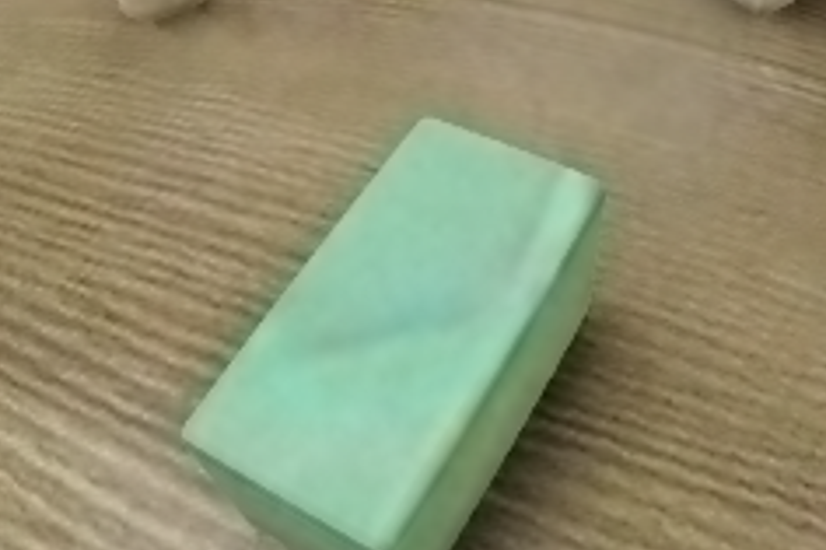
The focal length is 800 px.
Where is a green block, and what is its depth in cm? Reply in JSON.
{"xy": [488, 310], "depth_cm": 9.3}
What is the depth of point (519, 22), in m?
0.17
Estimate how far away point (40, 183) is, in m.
0.16
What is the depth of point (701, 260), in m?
0.13
